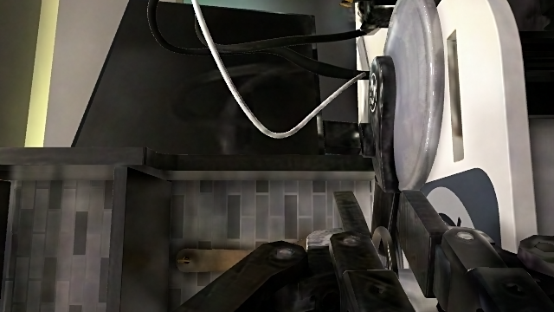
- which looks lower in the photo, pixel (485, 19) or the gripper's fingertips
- The gripper's fingertips
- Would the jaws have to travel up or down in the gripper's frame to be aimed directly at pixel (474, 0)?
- Up
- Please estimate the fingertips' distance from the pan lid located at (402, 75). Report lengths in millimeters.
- 121 mm
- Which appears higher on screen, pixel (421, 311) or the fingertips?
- The fingertips
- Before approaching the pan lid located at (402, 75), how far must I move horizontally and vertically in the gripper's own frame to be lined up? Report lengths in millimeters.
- Right 33 mm; up 39 mm
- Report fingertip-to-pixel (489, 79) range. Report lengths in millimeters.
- 72 mm
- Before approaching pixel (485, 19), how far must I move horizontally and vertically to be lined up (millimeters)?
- Right 46 mm; up 70 mm
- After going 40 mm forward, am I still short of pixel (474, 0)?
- Yep
